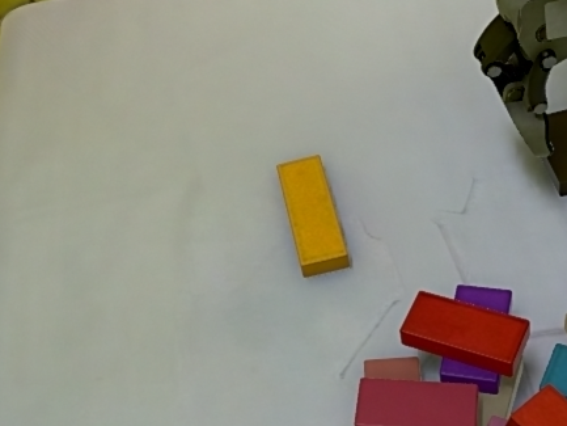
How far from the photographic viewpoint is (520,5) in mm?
567

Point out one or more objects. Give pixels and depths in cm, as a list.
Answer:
- red block (554,418): 53.0 cm
- crimson block (383,410): 55.4 cm

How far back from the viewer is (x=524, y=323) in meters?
0.562

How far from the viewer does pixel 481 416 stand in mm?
558

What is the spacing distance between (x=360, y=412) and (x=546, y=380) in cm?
9.3

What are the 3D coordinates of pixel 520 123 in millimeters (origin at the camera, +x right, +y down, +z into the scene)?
(132, -50, 618)

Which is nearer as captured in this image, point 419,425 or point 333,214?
point 419,425

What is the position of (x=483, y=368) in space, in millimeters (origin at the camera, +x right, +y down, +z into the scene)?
(101, 79, 561)

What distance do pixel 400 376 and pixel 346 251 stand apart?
9.5 centimetres

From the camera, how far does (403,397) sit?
557 millimetres

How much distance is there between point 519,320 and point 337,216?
0.477 ft

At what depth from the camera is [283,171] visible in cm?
70.1

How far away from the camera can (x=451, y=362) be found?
0.568 m

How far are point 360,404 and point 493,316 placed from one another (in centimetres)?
8.2

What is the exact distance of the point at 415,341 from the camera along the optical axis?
57.1 cm

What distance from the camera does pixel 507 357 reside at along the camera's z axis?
0.550m
